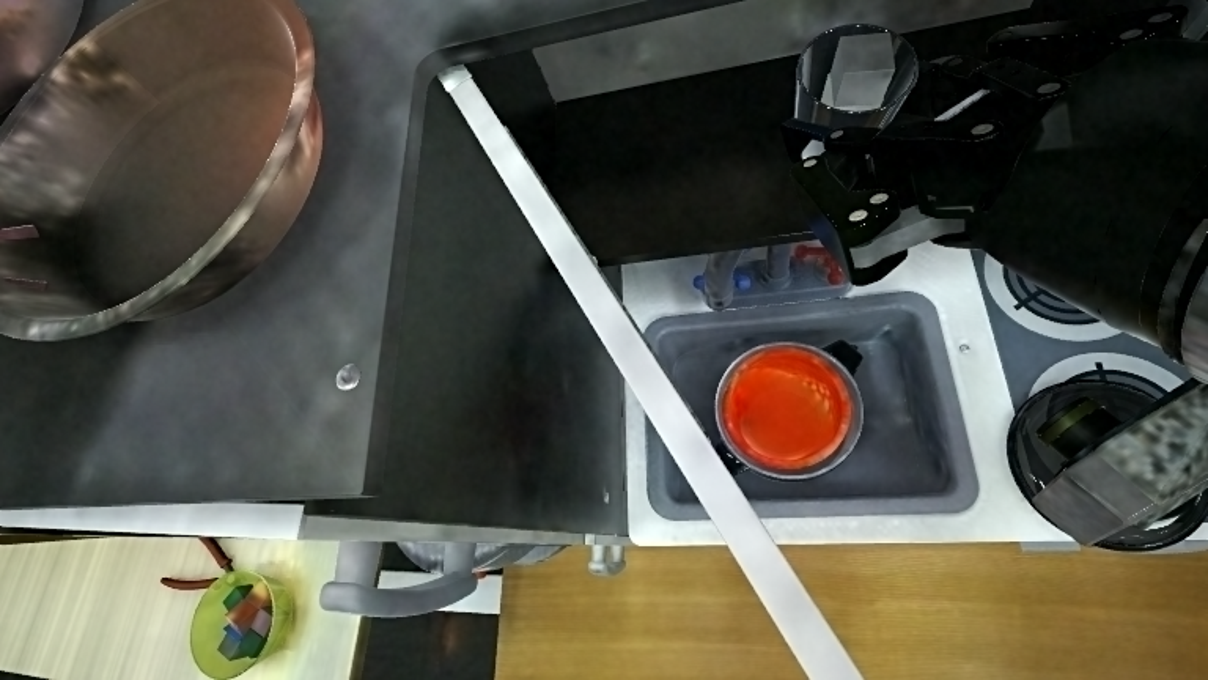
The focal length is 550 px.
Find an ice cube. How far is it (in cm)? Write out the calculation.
Position in the image: (853, 70)
Edges: (830, 72), (894, 67)
Size in the image = √((894 − 830)² + (72 − 67)²) = 64 px
Physical size ≈ 2.8 cm
Depth = focal length × physical size / size in the image = 550 × 2.8 / 64 = 24.1 cm
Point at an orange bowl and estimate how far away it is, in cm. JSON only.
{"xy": [765, 397], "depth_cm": 54.4}
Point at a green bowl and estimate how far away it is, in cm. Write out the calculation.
Position in the image: (209, 660)
Edges: (195, 611), (283, 642)
Size in the image = √((283 − 195)² + (642 − 611)²) = 93 px
Physical size ≈ 11.7 cm
Depth = focal length × physical size / size in the image = 550 × 11.7 / 93 = 69.2 cm
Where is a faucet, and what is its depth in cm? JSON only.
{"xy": [724, 273], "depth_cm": 36.5}
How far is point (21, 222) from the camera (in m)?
0.181
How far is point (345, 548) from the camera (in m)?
0.200
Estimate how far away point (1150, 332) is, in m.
0.144
